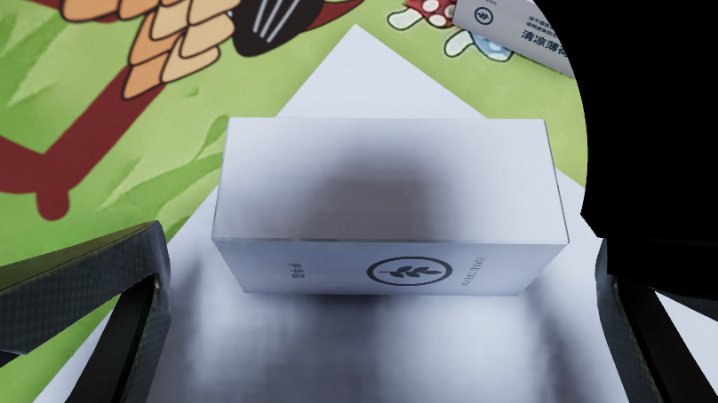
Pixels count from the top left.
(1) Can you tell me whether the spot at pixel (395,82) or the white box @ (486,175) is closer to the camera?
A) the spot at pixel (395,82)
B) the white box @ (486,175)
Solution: B
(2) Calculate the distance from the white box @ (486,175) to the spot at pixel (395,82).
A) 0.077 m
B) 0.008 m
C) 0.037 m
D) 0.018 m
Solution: A
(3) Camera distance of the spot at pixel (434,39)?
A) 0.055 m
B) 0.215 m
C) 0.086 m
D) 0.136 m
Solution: B
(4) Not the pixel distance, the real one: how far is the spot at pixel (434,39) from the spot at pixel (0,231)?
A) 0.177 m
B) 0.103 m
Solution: A
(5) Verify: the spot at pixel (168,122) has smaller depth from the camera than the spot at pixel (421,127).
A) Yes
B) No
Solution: B
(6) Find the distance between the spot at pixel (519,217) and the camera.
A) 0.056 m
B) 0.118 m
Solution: B
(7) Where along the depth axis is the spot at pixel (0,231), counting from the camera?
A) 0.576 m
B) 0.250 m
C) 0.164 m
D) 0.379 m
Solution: C
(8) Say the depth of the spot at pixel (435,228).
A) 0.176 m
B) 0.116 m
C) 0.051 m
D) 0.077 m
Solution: B
